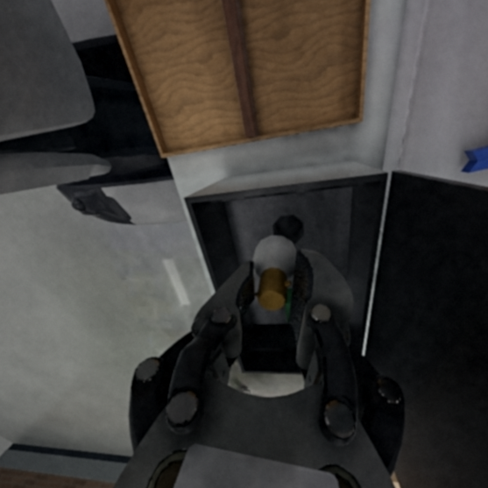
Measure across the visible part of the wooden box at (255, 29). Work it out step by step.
Real span ≈ 19.1 cm
Edge pixels: (123, 54), (369, 9)
Span in the image = √((369 − 123)² + (54 − 9)²) = 250 px
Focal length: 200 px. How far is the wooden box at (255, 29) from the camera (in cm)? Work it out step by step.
Distance from the camera = focal length × real span ÷ span in the image = 200 × 19.1 ÷ 250 = 15.3 cm
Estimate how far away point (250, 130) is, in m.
0.17
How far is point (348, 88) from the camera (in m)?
0.17
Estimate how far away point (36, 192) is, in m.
1.09
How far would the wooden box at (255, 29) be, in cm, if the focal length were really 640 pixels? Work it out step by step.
Distance from the camera = focal length × real span ÷ span in the image = 640 × 19.1 ÷ 250 = 48.9 cm
